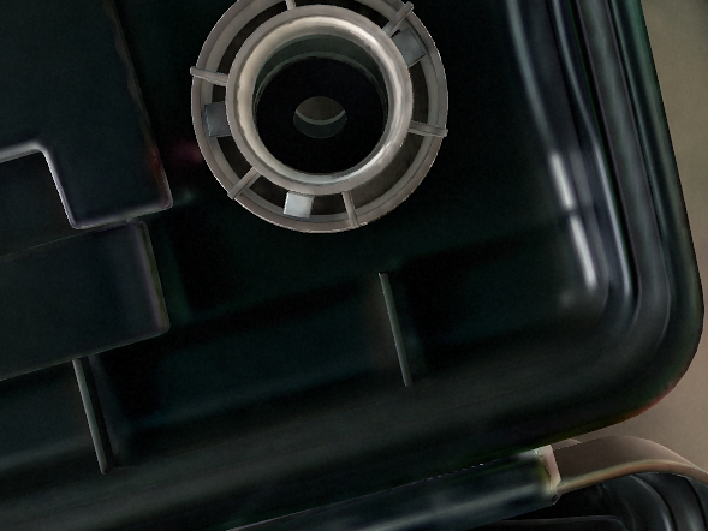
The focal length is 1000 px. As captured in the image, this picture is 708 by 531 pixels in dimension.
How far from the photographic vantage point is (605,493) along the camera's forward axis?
0.845ft

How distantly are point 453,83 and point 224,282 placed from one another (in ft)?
0.204

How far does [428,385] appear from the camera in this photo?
0.209m

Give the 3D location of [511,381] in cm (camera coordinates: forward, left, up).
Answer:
(20.2, -3.2, -2.3)

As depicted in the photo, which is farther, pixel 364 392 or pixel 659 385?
pixel 364 392

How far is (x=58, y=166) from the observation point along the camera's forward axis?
19.4cm

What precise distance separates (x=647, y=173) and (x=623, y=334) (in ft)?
0.105

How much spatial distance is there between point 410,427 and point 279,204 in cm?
5.1

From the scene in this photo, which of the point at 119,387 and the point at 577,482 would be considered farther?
the point at 119,387

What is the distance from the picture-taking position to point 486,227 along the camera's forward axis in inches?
8.17

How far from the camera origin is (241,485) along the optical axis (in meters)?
0.196

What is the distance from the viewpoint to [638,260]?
0.195 metres

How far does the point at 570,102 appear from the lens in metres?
0.202

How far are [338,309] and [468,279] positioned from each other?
28 mm

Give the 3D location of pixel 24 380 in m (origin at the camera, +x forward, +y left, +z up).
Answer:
(0.209, 0.069, -0.024)

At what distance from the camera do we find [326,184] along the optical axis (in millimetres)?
176
